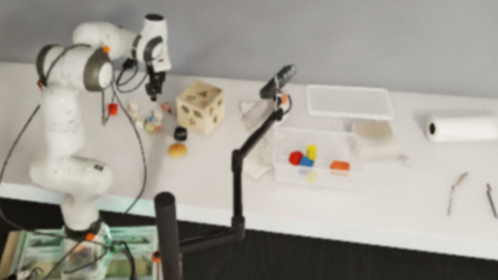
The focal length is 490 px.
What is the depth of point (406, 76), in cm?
205.6
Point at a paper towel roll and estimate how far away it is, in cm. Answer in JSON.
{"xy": [479, 127], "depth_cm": 179.1}
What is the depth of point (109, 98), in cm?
215.9
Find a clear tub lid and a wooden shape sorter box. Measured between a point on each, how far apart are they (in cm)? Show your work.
Clear tub lid: at (356, 106), depth ≈ 203.7 cm
Wooden shape sorter box: at (211, 95), depth ≈ 192.7 cm
Gap in the image plane ≈ 61.4 cm
Depth gap = 203.7 - 192.7 = 11.0 cm
Distance = sqrt(gap in the image plane^2 + depth gap^2) = sqrt(61.4^2 + 11.0^2) = 62.4 cm
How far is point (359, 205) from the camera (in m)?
1.64
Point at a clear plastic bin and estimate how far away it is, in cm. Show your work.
Pixel: (346, 149)
Edge pixels: (272, 154), (362, 162)
Span in pixels = sqrt((362 - 272)^2 + (162 - 154)^2) = 90 px
Physical span ≈ 31.0 cm
Depth = focal length * physical span / span in pixels = 490 * 31.0 / 90 = 168.8 cm
